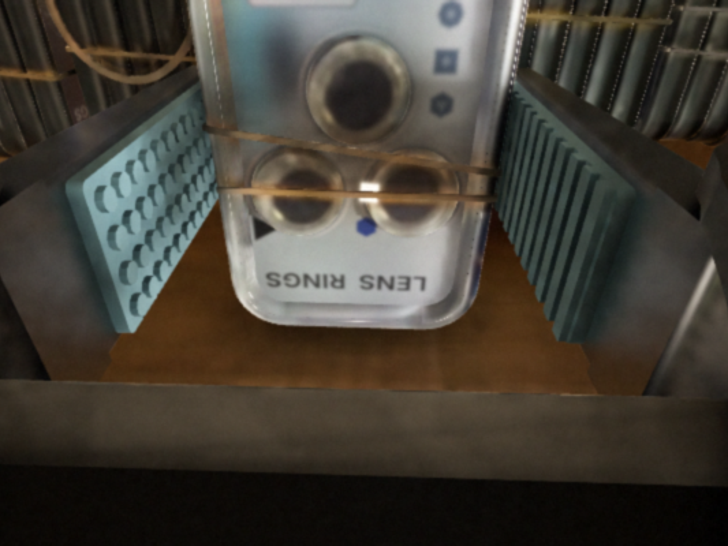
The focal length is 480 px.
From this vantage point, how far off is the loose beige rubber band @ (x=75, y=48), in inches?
5.7 in
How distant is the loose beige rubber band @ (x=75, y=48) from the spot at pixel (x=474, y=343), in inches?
5.8 in
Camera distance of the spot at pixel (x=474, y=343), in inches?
5.0 in
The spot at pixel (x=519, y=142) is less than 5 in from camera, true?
yes
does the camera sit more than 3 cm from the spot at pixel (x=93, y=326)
yes
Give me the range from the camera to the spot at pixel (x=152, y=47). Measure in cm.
14.7 cm
